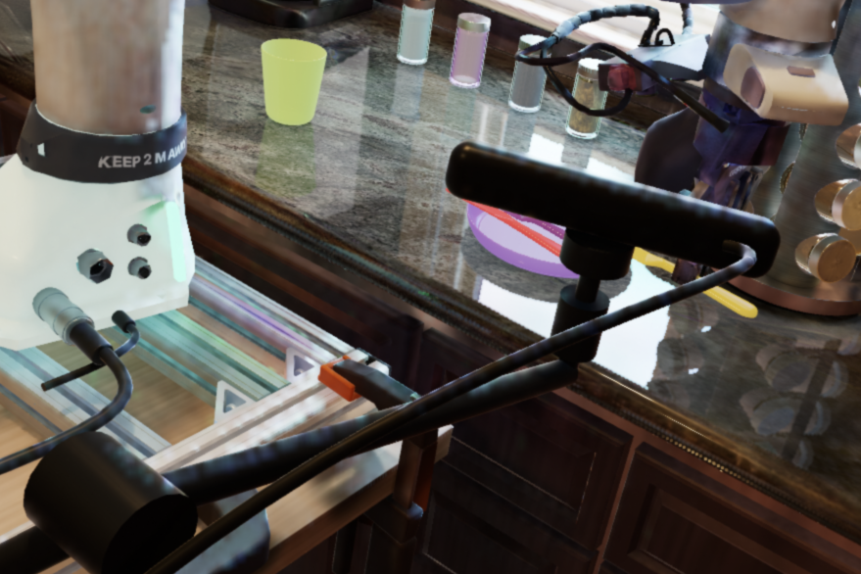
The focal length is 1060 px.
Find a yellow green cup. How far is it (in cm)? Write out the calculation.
Position in the image: (296, 75)
Edges: (294, 39), (294, 125)
Size in pixels = 125 - 39 = 86 px
Real size ≈ 10.5 cm
Depth = focal length × real size / size in pixels = 1060 × 10.5 / 86 = 129.4 cm
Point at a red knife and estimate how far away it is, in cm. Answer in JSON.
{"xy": [542, 242], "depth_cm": 106.8}
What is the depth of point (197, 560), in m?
0.674
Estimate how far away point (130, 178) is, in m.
0.816
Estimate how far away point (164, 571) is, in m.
0.346
